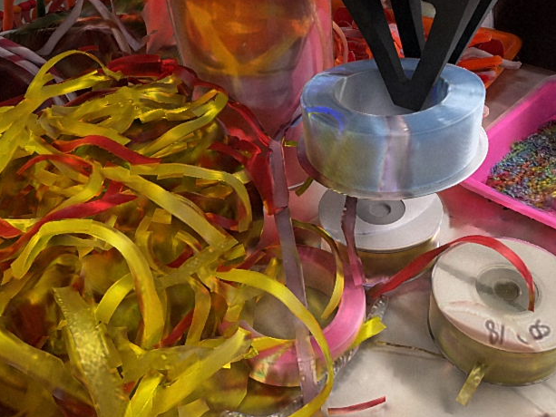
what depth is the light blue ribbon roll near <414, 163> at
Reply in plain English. The light blue ribbon roll near <414, 163> sits 198mm from the camera.
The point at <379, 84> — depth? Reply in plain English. The point at <379, 84> lies at roughly 246mm from the camera.
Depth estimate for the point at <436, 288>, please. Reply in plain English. Relative to the camera, the point at <436, 288> sits at a depth of 233mm.
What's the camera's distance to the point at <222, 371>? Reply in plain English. The camera is separated from the point at <222, 371> by 229mm.
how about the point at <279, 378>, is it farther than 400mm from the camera No.
